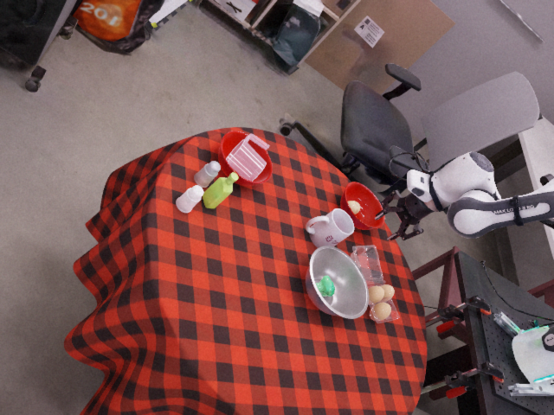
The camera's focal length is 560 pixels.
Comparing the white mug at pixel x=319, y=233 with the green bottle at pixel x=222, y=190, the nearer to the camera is the green bottle.
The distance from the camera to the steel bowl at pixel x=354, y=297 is 147 cm.
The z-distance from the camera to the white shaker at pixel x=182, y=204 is 129 cm.
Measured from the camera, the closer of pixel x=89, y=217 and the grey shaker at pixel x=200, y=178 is the grey shaker at pixel x=200, y=178.
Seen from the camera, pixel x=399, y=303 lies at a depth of 165 cm.
